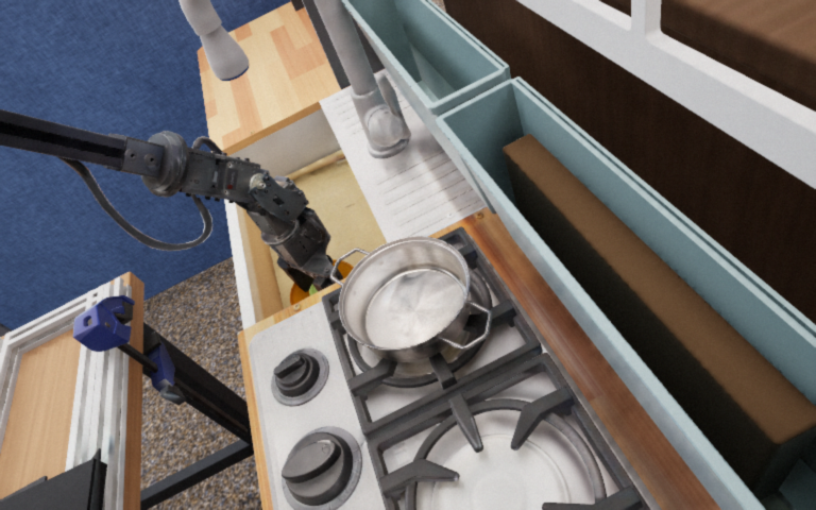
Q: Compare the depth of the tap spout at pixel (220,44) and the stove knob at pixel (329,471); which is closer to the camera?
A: the stove knob
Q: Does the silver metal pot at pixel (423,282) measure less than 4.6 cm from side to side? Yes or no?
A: no
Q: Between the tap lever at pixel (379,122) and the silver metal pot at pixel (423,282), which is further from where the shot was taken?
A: the tap lever
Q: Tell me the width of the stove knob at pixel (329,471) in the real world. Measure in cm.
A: 5 cm
